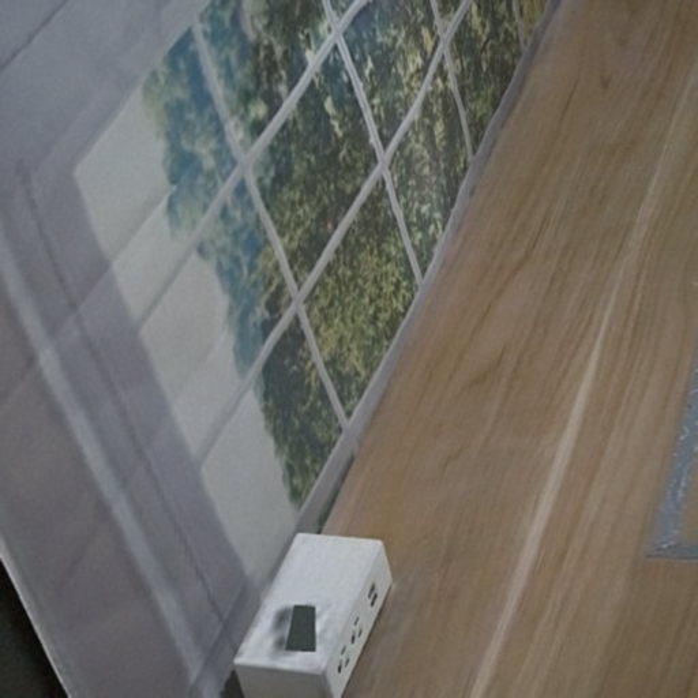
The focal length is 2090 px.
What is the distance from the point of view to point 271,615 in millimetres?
1536

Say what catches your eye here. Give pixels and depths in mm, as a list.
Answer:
- white box [326, 649]: 1496 mm

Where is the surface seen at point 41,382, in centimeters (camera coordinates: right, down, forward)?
(-20.0, 2.2, 135.9)

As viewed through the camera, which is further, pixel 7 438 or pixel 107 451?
pixel 107 451

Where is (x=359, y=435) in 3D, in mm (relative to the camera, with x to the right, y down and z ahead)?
(9, 73, 1770)

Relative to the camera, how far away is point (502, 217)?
6.474ft

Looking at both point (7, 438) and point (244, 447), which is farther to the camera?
point (244, 447)

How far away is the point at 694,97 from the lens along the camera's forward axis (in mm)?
2079

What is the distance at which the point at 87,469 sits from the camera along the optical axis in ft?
4.61

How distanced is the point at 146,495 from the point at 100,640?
112 mm

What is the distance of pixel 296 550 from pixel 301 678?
12.7cm

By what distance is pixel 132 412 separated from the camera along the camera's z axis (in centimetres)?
146.0

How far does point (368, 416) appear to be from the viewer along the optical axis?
1787mm

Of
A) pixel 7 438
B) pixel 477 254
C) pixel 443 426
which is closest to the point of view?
pixel 7 438

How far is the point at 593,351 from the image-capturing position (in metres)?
1.79

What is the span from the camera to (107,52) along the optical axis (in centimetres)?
142.6

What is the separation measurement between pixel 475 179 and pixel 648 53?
26.0cm

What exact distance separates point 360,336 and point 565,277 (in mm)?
218
